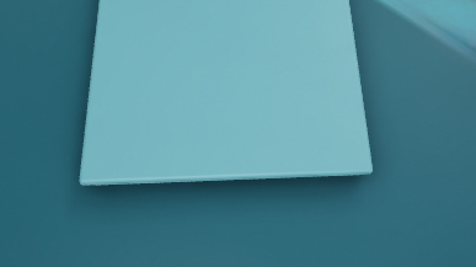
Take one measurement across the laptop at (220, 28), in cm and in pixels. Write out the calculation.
True size: about 23.9 cm
Edge pixels: (95, 32), (352, 25)
Size in pixels = sqrt((352 - 95)^2 + (32 - 25)^2) = 257 px
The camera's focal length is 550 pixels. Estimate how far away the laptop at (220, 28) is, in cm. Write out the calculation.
Depth = focal length * true size / size in pixels = 550 * 23.9 / 257 = 51.1 cm
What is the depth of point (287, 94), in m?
0.48
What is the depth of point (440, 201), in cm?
47.0
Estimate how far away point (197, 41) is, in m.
0.51
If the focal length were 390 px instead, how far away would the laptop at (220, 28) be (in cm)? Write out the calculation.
Depth = focal length * true size / size in pixels = 390 * 23.9 / 257 = 36.3 cm
